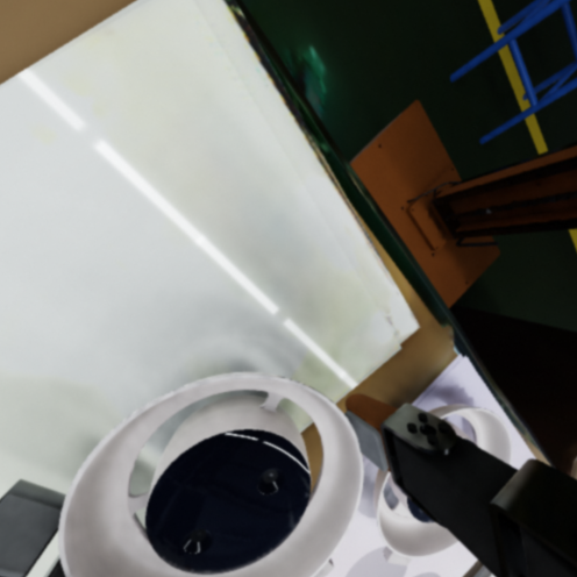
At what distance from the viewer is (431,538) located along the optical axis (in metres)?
0.19

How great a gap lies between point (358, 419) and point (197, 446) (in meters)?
0.09

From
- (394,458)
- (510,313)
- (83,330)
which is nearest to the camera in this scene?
(394,458)

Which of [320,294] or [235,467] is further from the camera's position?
[320,294]

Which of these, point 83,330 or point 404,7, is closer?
point 83,330

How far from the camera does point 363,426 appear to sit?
10.7 cm

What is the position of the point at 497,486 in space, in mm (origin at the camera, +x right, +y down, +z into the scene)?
(69, 66, 66)

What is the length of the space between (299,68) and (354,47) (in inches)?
9.50

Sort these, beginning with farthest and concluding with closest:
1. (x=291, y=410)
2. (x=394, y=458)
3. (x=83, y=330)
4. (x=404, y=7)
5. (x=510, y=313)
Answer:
1. (x=510, y=313)
2. (x=404, y=7)
3. (x=291, y=410)
4. (x=83, y=330)
5. (x=394, y=458)

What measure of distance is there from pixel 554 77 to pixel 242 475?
1.72 meters

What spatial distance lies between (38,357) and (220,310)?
0.11 m

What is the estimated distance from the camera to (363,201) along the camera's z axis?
163mm

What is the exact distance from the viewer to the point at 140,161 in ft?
0.38

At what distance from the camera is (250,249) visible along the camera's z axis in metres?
0.14

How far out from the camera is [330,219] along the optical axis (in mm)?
146

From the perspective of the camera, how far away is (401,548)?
0.576ft

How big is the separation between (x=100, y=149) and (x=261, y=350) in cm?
15.1

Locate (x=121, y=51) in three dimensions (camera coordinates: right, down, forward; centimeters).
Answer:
(-8.7, -12.2, 10.7)

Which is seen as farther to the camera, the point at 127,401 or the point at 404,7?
the point at 404,7

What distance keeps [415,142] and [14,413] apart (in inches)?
33.53

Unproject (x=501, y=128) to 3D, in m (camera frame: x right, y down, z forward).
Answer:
(0.932, -0.693, 0.903)

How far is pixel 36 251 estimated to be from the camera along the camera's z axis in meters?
0.11

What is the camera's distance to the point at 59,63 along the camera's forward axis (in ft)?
0.34
